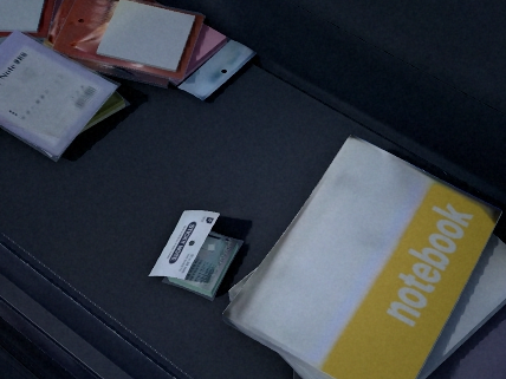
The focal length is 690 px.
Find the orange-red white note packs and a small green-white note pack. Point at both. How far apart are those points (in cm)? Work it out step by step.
Orange-red white note packs: pixel (153, 47), depth ~ 68.7 cm
Small green-white note pack: pixel (206, 252), depth ~ 57.7 cm
Offset across the image ~ 20.9 cm
Depth offset = 68.7 - 57.7 = 11.0 cm
Distance = sqrt(offset across the image**2 + depth offset**2) = sqrt(20.9**2 + 11.0**2) = 23.6 cm
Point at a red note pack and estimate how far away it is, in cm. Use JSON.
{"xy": [125, 76], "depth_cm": 67.5}
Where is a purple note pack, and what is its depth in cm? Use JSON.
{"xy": [31, 100], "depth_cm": 64.8}
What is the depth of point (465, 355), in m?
0.54
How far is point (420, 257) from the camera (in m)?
0.55
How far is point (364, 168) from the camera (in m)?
0.59
